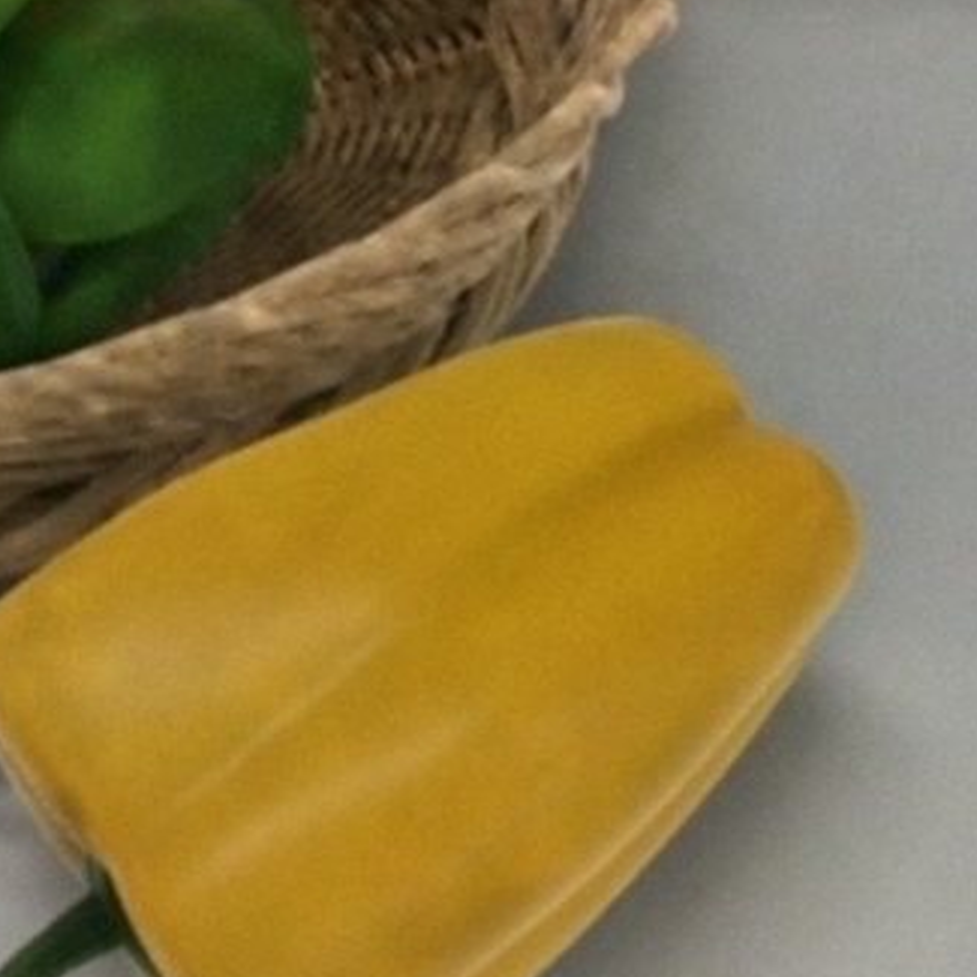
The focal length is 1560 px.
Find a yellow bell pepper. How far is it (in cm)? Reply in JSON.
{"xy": [398, 731], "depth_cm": 13.8}
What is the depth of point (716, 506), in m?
0.156
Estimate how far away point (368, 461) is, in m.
0.155
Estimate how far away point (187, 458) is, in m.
0.194
